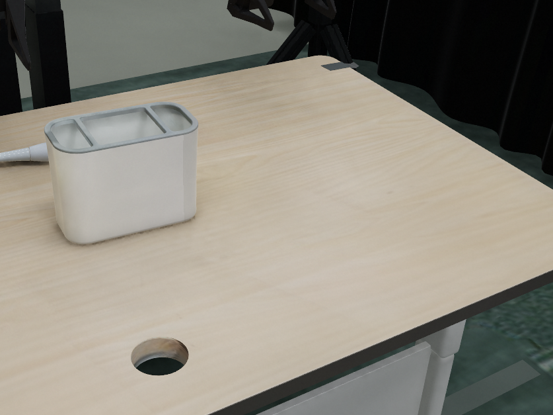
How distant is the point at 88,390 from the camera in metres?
0.687

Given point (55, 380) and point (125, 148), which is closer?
point (55, 380)

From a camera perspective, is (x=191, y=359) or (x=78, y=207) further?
(x=78, y=207)

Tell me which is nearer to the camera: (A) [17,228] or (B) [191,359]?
(B) [191,359]

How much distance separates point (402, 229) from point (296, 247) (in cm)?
12.7

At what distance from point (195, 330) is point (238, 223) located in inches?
7.29

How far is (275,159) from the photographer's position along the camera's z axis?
1042 millimetres

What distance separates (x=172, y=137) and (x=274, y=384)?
28.0cm

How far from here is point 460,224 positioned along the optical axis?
3.069 feet

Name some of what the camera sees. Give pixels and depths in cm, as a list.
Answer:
- white toothbrush holder [125,174]: 83.8 cm
- white electric toothbrush [41,156]: 99.0 cm

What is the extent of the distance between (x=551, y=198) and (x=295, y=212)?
31.7 cm

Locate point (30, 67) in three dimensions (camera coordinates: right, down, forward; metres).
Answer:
(-0.278, -0.157, 0.947)

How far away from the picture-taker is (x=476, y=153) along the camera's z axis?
108.5 cm

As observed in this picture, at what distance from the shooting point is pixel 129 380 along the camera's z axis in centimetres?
69.9

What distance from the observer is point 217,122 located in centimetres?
111.9

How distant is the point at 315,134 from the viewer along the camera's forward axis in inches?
43.51

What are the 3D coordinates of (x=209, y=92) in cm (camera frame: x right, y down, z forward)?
(-9.7, -16.5, 120.0)

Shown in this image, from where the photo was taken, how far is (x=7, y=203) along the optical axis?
36.29 inches
